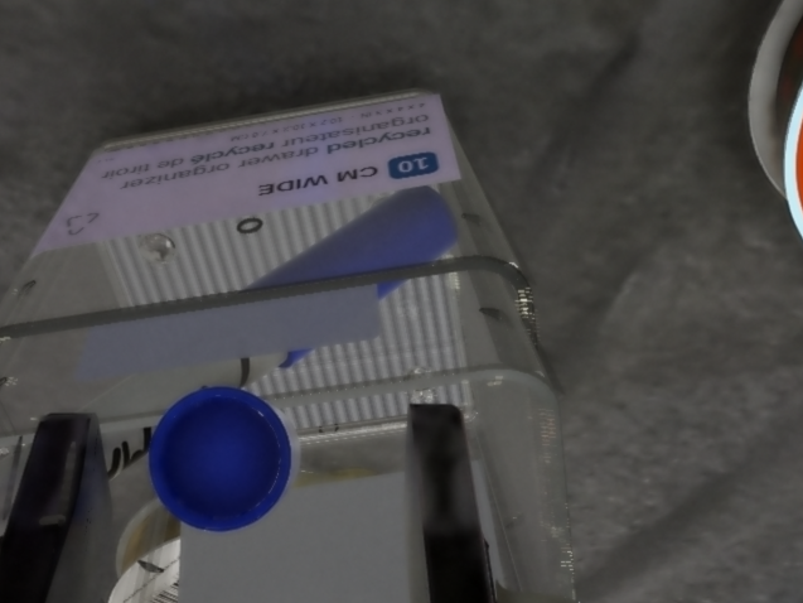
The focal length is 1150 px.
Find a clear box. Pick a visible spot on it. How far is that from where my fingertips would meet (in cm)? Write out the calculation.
Where the fingertips would meet: pixel (257, 459), depth ~ 15.2 cm
Clear box: pixel (280, 183), depth ~ 22.6 cm
Ahead = object depth - fingertip depth = 22.6 - 15.2 = 7.4 cm
Right of the fingertips ~ 0.0 cm
Down from the fingertips ~ -4.0 cm
Total distance = sqrt(ahead**2 + right**2 + down**2) = sqrt(7.4**2 + 0.0**2 + (-4.0)**2) = 8.4 cm
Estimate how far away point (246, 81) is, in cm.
25.6
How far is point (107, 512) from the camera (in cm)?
15.2
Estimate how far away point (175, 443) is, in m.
0.131
